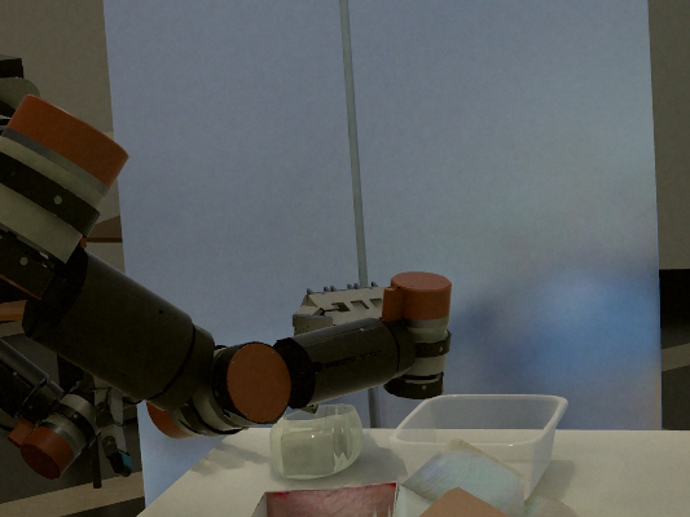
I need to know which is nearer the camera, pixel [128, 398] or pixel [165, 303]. Pixel [165, 303]
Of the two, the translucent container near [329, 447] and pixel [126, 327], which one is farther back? The translucent container near [329, 447]
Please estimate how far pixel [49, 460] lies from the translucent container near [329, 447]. 0.50 m
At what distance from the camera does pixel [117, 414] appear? 2.79 m
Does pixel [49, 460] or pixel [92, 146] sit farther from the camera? Pixel [49, 460]
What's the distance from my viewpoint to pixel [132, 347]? 2.19 m
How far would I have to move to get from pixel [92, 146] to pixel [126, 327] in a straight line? 0.19 m
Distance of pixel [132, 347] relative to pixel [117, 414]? 0.61 m
